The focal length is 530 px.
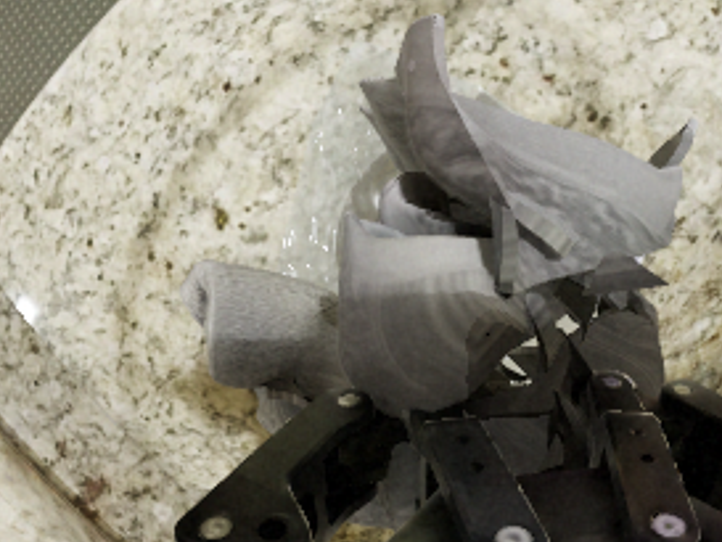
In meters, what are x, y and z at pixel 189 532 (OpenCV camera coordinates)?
(-0.029, 0.042, 0.075)

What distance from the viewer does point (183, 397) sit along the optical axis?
0.308 meters

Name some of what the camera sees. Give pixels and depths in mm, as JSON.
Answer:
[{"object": "grey towel", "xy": [448, 297], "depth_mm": 105}]

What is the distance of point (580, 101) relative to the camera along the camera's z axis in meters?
0.232

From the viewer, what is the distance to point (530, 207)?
106 mm

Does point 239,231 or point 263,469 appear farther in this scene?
point 239,231

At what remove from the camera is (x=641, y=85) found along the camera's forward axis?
0.225 m

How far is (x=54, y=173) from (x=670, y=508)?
31.9 centimetres

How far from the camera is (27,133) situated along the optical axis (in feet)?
0.862

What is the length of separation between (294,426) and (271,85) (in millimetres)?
188

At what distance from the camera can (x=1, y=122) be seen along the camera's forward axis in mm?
1134

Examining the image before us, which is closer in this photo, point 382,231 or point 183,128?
point 382,231

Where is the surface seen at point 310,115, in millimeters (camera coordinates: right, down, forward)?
(-25, -76, 248)

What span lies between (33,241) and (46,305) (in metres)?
0.042

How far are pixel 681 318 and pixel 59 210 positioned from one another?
0.364m

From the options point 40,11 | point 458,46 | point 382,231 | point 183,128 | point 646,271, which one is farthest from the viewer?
point 40,11

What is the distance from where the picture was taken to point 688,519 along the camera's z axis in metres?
0.064

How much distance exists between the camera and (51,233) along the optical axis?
0.922 feet
